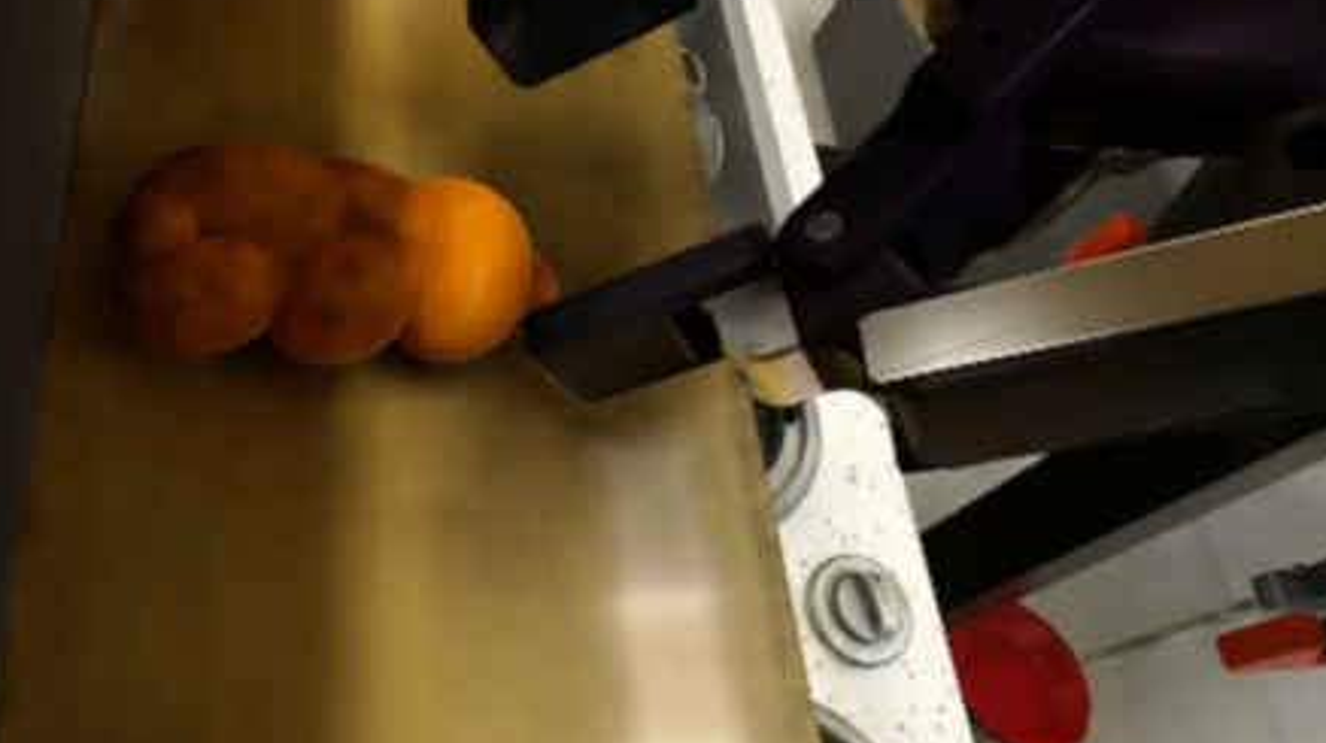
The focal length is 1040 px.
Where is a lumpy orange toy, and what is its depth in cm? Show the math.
Position in the image: (268, 250)
Edge pixels: (112, 240), (552, 270)
Size in the image = √((552 - 112)² + (270 - 240)²) = 441 px
True size ≈ 7.7 cm
Depth = focal length × true size / size in the image = 1040 × 7.7 / 441 = 18.2 cm
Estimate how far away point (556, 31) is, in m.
0.19
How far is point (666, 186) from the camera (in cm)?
23.5
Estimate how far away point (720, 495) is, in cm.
20.2
